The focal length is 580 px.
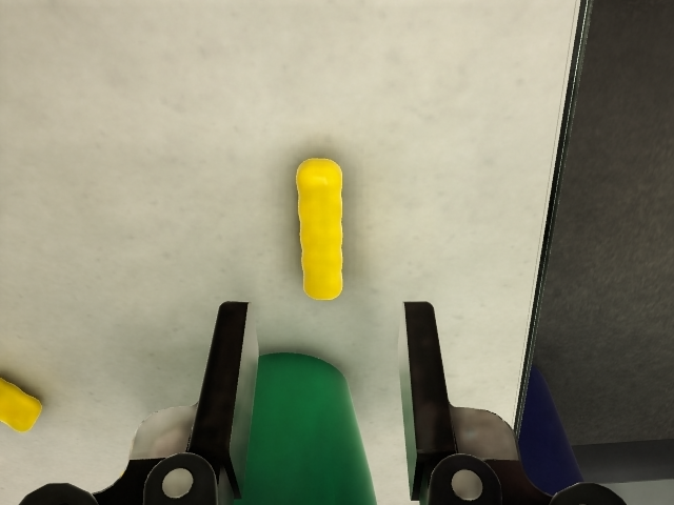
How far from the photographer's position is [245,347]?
0.412 ft

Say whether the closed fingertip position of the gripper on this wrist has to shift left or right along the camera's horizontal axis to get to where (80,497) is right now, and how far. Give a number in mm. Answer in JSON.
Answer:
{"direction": "left", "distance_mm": 40}

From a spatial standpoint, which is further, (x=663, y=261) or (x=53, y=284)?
(x=663, y=261)

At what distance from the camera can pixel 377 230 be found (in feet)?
0.597

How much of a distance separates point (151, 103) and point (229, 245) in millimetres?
52

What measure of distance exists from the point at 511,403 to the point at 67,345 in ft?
0.593

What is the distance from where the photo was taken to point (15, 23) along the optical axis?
5.39 inches

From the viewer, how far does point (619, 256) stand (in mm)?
1388

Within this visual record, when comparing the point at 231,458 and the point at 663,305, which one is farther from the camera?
the point at 663,305

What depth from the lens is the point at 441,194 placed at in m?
0.172

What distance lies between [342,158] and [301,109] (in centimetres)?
1.9

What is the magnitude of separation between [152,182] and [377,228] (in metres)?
0.069

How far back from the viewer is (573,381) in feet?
5.686

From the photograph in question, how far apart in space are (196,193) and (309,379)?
0.268 ft

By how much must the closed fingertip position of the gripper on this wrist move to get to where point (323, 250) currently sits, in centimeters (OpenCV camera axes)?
(-0.1, -1.7, 3.1)

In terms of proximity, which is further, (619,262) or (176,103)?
(619,262)

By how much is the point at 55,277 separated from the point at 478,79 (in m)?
0.148

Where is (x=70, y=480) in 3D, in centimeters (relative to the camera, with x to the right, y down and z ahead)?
(-13.4, 11.4, 29.1)

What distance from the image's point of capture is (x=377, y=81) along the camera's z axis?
0.485 ft

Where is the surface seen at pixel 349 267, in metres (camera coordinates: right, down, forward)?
(0.004, 0.005, 0.193)

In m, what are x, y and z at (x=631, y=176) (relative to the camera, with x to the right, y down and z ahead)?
(0.623, -0.161, 1.230)

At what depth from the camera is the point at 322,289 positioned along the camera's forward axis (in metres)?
0.182

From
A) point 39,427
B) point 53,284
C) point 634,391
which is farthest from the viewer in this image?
point 634,391

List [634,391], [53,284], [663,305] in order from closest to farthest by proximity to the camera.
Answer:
[53,284] → [663,305] → [634,391]

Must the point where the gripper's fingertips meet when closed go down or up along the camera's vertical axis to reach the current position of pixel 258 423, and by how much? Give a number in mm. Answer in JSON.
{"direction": "down", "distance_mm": 40}

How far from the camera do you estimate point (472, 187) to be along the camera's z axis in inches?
6.73

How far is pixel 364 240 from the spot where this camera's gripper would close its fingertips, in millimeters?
51
